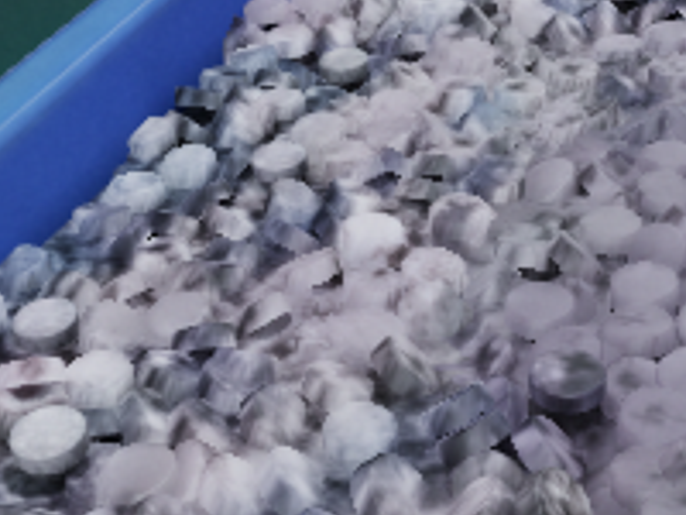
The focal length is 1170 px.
- Which of the spot at pixel [488, 125] and the spot at pixel [73, 362] is at the front, depth-wise?
a) the spot at pixel [73, 362]
b) the spot at pixel [488, 125]
- a) the spot at pixel [73, 362]
- What is the Euclidean distance between the spot at pixel [512, 269] and the spot at pixel [166, 403]?
a) 6.6 centimetres
b) 4.0 centimetres
c) 2.4 centimetres
- a) 6.6 centimetres
- distance camera the spot at pixel [197, 492]
a) 10.0 centimetres
b) 16.6 centimetres
c) 46.1 centimetres
d) 27.7 centimetres
- b) 16.6 centimetres
- the depth at the spot at pixel [512, 269]?
a) 44.4 centimetres
b) 94.8 centimetres
c) 20.8 centimetres
d) 202.2 centimetres
- c) 20.8 centimetres
- Give me the range from the camera to the spot at pixel [536, 163].
a) 14.2 centimetres
b) 24.4 centimetres
c) 4.8 centimetres
d) 8.2 centimetres
- b) 24.4 centimetres
- Give me the direct distance from the spot at pixel [509, 8] to the spot at pixel [73, 362].
a) 15.7 centimetres
b) 4.7 centimetres
c) 8.6 centimetres
d) 28.6 centimetres
- a) 15.7 centimetres
